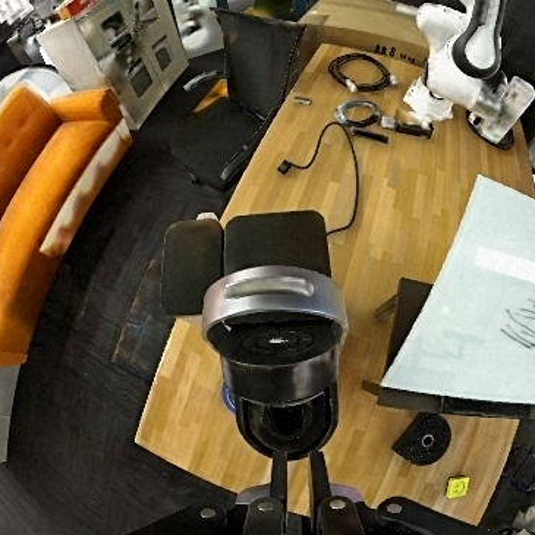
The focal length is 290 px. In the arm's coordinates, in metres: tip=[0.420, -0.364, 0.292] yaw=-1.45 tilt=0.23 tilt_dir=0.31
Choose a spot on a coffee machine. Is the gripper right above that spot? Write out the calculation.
Coffee machine: pixel (299, 411)
Spot straight below the gripper: (300, 403)
Offset right in the picture ≈ 0.000 m
Offset up in the picture ≈ -0.011 m
Picture right, in the arm's axes = (cos(yaw), sin(yaw)) = (cos(-1.45), sin(-1.45)) = (0.121, -0.993)
Picture up, in the arm's axes = (-sin(yaw), cos(yaw)) = (0.993, 0.121)
Move = offset right × picture right + offset up × picture up = 0.000 × (0.121, -0.993) + (-0.011) × (0.993, 0.121) = (-0.011, -0.001) m
Goal = tip + move = (0.420, -0.364) + (-0.011, -0.001) = (0.409, -0.365) m
Distance to move = √((-0.011)² + (-0.001)²) = 0.011 m
Lined up (within 0.02 m)? 0.011 < 0.02, so yes
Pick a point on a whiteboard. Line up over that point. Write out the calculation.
Whiteboard: pixel (488, 339)
Spot straight below the gripper: (300, 403)
Offset right in the picture ≈ 0.235 m
Offset up in the picture ≈ 0.067 m
Picture right, in the arm's axes = (cos(yaw), sin(yaw)) = (cos(-1.45), sin(-1.45)) = (0.121, -0.993)
Picture up, in the arm's axes = (-sin(yaw), cos(yaw)) = (0.993, 0.121)
Move = offset right × picture right + offset up × picture up = 0.235 × (0.121, -0.993) + 0.067 × (0.993, 0.121) = (0.095, -0.225) m
Goal = tip + move = (0.420, -0.364) + (0.095, -0.225) = (0.515, -0.589) m
Distance to move = √(0.095² + (-0.225)²) = 0.244 m
Already lined up (within 0.02 m)? 0.244 ≥ 0.02, so no
